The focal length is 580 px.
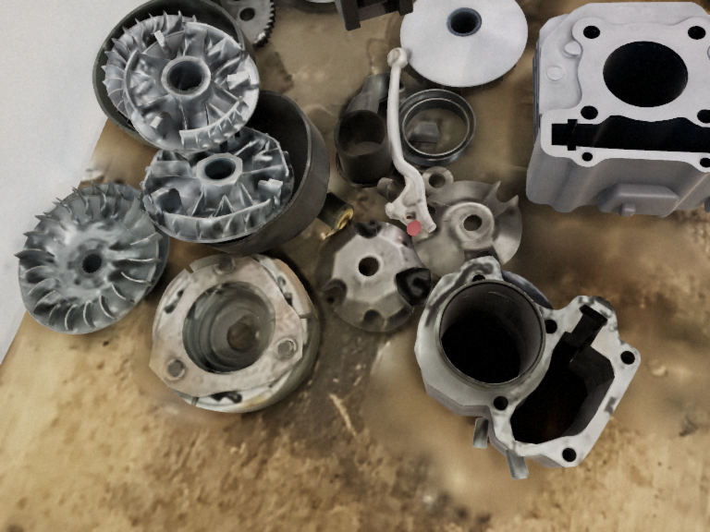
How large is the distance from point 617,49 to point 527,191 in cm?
10.8

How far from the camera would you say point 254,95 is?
457 mm

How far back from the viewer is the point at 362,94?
0.500 meters

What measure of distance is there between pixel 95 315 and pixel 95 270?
5.2 centimetres

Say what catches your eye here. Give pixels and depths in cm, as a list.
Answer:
- fan pulley (101,304): 43.3 cm
- worn cylinder block (471,326): 42.6 cm
- worn clutch assembly (201,349): 43.6 cm
- variator (213,57): 45.9 cm
- dull ramp plate (393,292): 43.2 cm

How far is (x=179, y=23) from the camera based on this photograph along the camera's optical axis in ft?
1.616

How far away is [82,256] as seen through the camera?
18.25 inches

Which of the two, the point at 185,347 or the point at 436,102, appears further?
the point at 436,102

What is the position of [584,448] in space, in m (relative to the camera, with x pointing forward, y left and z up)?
(0.321, -0.128, -0.102)

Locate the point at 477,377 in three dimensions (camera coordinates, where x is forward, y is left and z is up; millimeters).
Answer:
(413, -88, -80)

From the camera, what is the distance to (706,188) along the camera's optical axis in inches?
14.72

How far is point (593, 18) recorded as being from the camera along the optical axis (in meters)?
0.386

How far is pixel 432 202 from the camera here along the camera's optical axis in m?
0.444

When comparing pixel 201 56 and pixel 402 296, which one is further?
pixel 201 56

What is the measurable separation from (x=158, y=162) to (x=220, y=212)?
0.070m

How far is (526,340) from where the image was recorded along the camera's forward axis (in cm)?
37.6

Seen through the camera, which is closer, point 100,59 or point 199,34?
point 199,34

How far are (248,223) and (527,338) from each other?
211 millimetres
